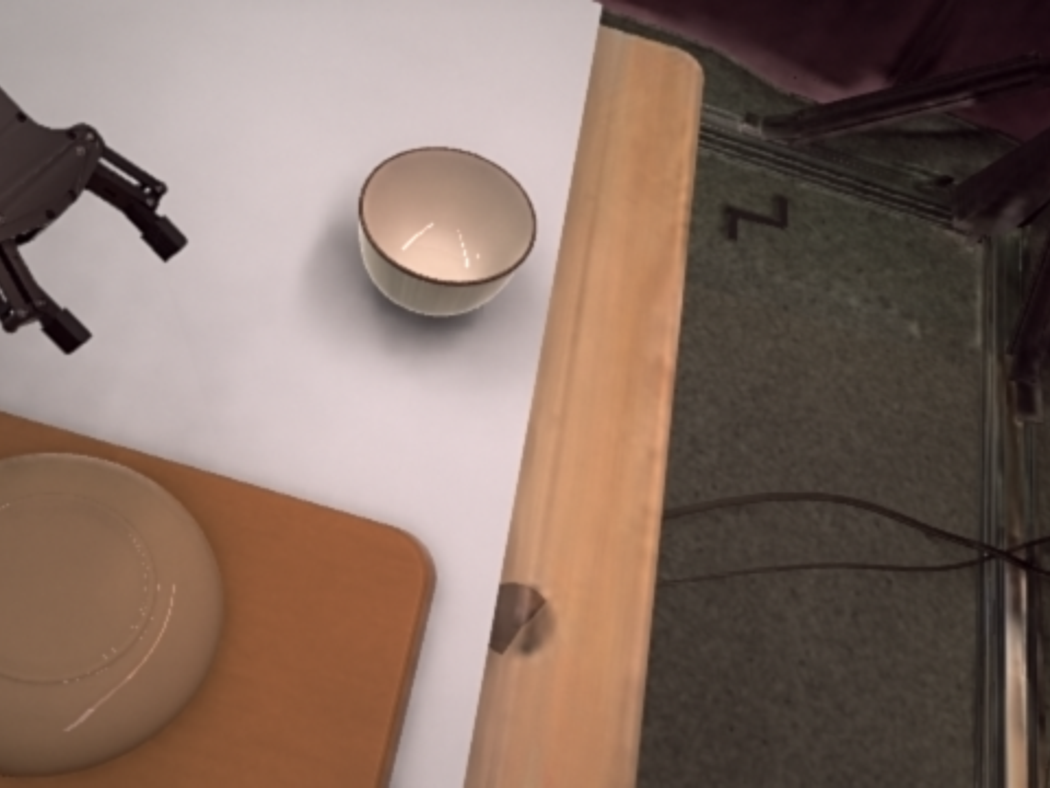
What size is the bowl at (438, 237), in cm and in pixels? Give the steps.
Actual size ≈ 11.7 cm
Edges: (358, 230), (535, 230)
Size in pixels = 535 - 358 = 177 px
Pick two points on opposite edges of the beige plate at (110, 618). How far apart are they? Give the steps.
Actual size ≈ 17.2 cm
Edges: (44, 453), (44, 777)
Size in pixels = 777 - 453 = 324 px
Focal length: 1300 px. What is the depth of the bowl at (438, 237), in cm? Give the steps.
Distance = focal length · actual size / size in pixels = 1300 · 11.7 / 177 = 85.9 cm
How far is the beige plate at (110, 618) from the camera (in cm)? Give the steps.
Distance = focal length · actual size / size in pixels = 1300 · 17.2 / 324 = 69.0 cm
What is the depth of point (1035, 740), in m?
1.488
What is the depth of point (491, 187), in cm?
87.1
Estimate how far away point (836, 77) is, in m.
2.033
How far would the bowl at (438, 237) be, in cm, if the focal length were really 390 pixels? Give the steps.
Distance = focal length · actual size / size in pixels = 390 · 11.7 / 177 = 25.8 cm
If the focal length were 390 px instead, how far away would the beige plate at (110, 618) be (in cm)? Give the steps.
Distance = focal length · actual size / size in pixels = 390 · 17.2 / 324 = 20.7 cm
